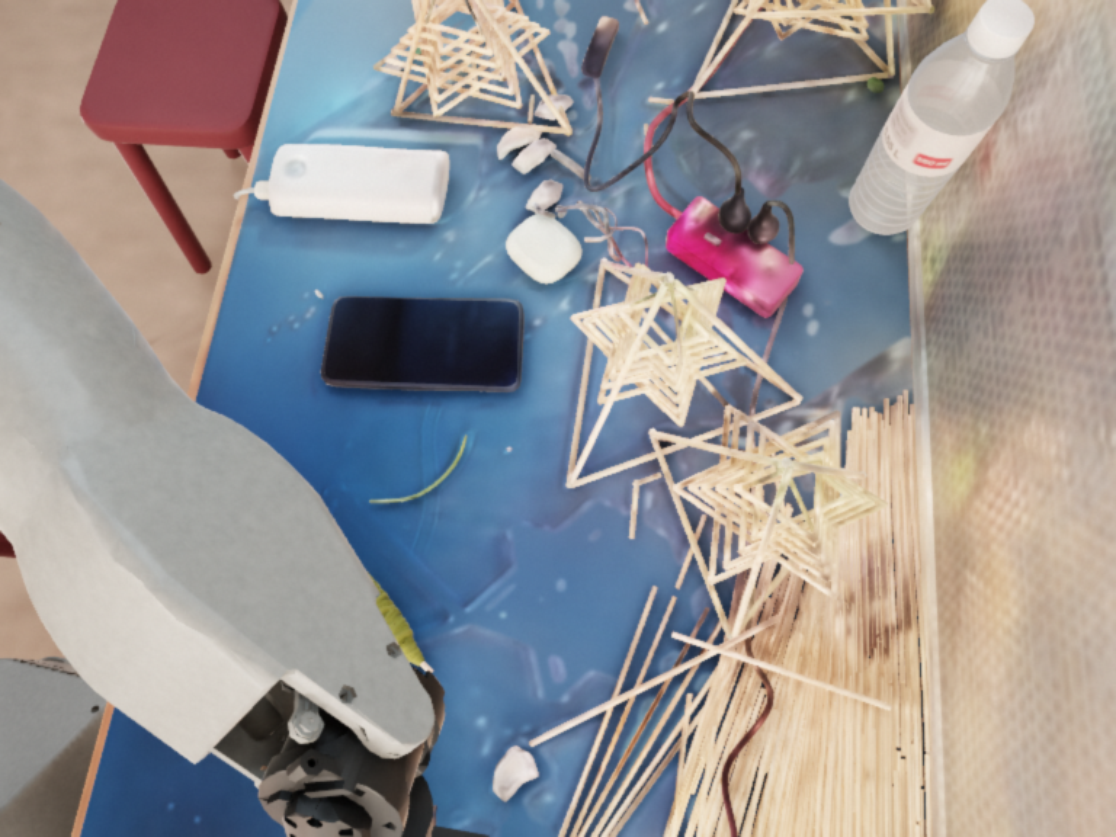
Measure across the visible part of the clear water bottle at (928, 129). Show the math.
Actual size ≈ 6.4 cm
Edges: (896, 104), (966, 159)
Size in the image = √((966 − 896)² + (159 − 104)²) = 89 px
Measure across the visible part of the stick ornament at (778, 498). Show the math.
Actual size ≈ 12.5 cm
Edges: (746, 415), (812, 585)
Size in the image = √((812 − 746)² + (585 − 415)²) = 182 px
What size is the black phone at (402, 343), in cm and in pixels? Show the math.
Actual size ≈ 16.6 cm
Edges: (325, 342), (522, 345)
Size in the image = √((522 − 325)² + (345 − 342)²) = 197 px
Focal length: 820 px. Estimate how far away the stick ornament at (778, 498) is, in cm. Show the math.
Depth = focal length × actual size / size in the image = 820 × 12.5 / 182 = 56.3 cm
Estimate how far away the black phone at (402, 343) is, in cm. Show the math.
Depth = focal length × actual size / size in the image = 820 × 16.6 / 197 = 69.1 cm
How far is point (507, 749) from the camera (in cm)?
58.5
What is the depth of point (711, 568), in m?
0.58
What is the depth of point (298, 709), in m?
0.32
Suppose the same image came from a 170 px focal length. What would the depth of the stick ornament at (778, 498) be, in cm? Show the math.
Depth = focal length × actual size / size in the image = 170 × 12.5 / 182 = 11.7 cm
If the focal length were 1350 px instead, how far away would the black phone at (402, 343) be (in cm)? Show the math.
Depth = focal length × actual size / size in the image = 1350 × 16.6 / 197 = 113.8 cm
